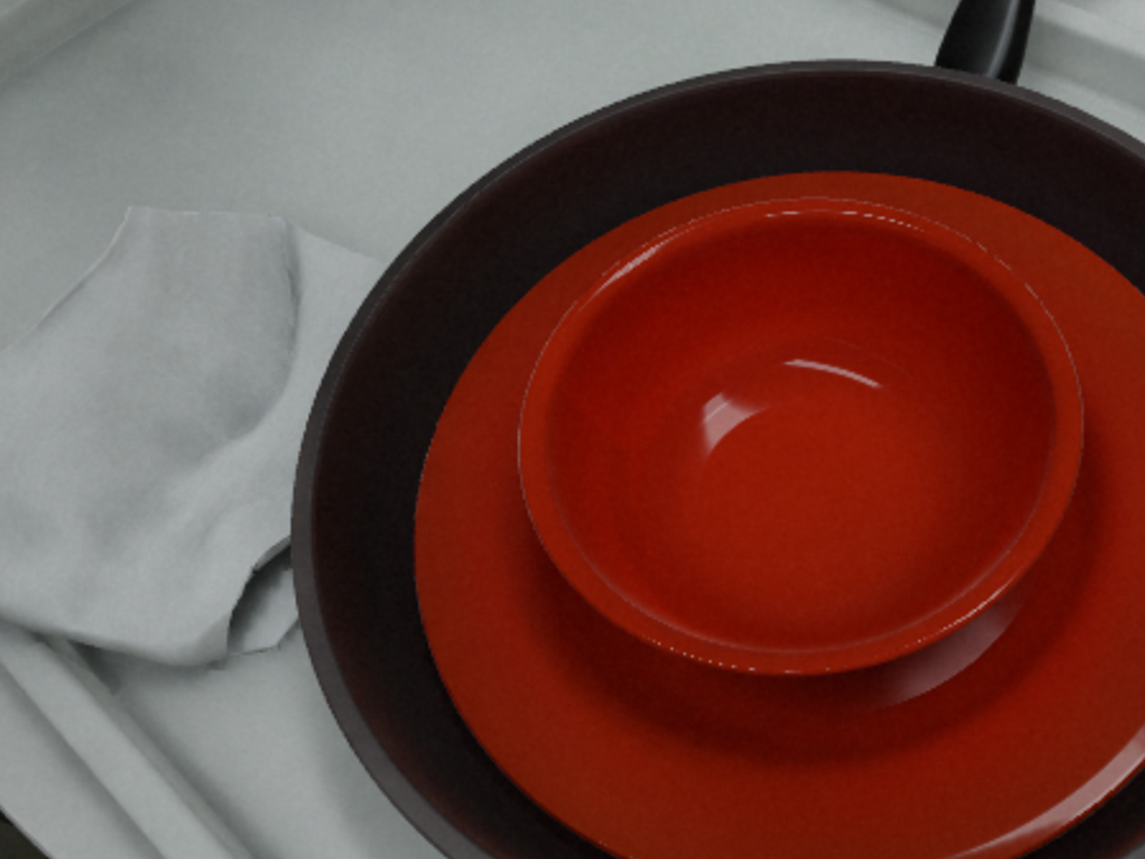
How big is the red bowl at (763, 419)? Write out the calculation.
Actual size ≈ 16.2 cm
Edges: (518, 438), (1083, 438)
Size in pixels = 1083 - 518 = 565 px
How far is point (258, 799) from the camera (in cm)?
35.9
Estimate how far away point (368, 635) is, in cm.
34.8
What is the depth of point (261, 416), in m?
0.432
